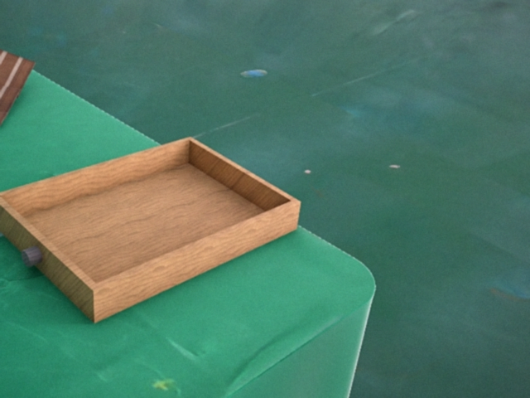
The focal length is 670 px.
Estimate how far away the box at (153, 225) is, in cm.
76.8
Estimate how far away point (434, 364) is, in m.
1.61
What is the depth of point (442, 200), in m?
2.32
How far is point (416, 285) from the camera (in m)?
1.88
